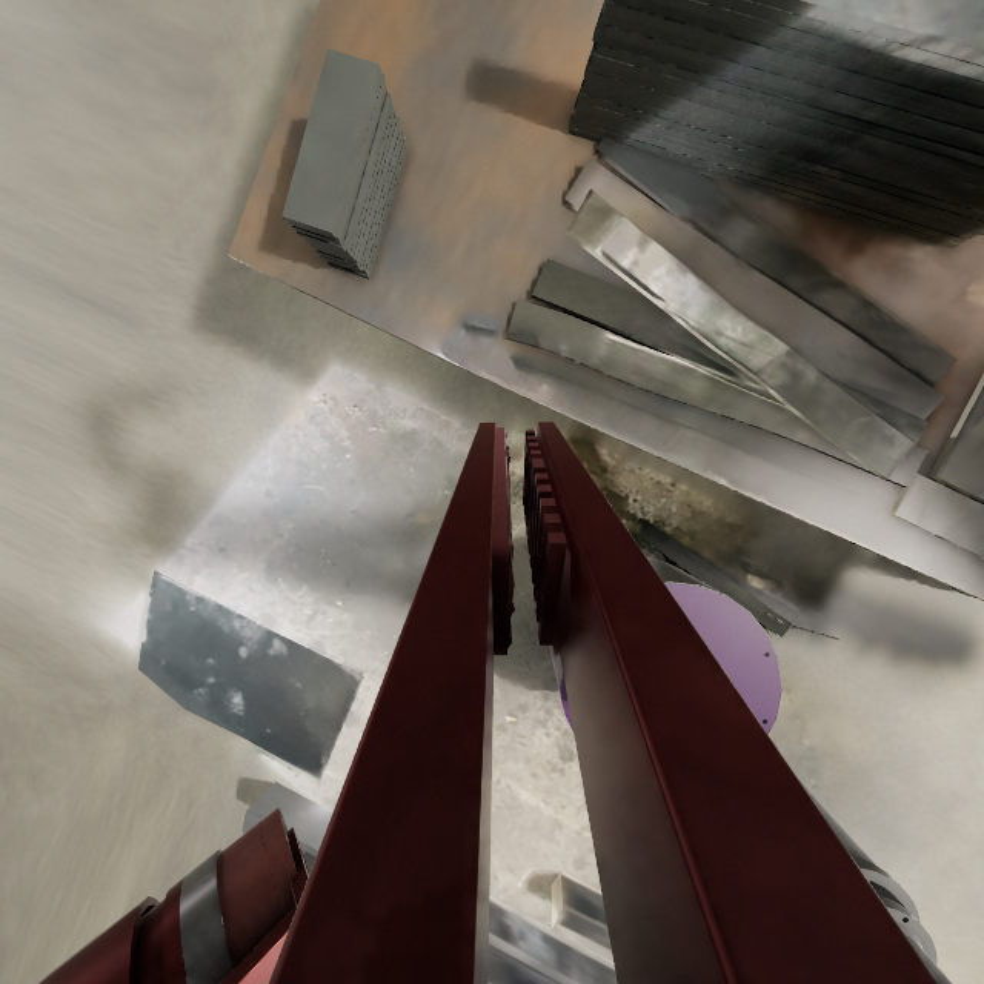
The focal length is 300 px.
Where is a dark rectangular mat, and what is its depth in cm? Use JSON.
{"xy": [229, 686], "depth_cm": 120.2}
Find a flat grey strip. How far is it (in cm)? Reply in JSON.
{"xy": [589, 302], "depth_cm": 38.0}
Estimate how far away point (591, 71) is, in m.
0.318
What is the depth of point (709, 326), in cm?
36.6
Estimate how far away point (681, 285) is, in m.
0.358
